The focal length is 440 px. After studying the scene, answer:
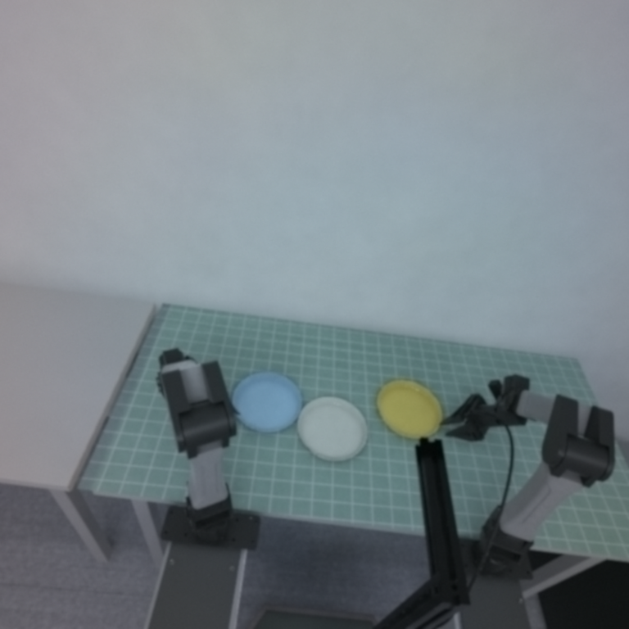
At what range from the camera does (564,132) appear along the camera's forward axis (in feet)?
3.108

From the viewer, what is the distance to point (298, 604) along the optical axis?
148.8cm

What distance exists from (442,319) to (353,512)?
2.140ft

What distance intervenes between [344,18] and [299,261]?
0.587m

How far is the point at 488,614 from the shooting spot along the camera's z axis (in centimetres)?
88.7

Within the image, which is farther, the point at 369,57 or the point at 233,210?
the point at 233,210

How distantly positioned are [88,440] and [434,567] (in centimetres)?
85.8

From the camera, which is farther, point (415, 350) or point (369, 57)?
point (415, 350)

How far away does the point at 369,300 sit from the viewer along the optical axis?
1321 millimetres

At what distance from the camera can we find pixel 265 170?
3.407 feet

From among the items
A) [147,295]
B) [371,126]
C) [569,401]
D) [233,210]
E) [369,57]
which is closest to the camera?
[569,401]

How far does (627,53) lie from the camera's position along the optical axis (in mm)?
838

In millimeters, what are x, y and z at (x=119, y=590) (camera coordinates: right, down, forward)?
(-644, 912, 1440)

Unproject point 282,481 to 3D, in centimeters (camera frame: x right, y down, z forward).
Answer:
(-7.4, 39.5, 102.6)

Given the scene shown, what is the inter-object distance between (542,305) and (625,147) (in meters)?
0.483

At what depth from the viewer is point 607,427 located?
0.739 meters

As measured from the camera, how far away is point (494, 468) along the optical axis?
113.4cm
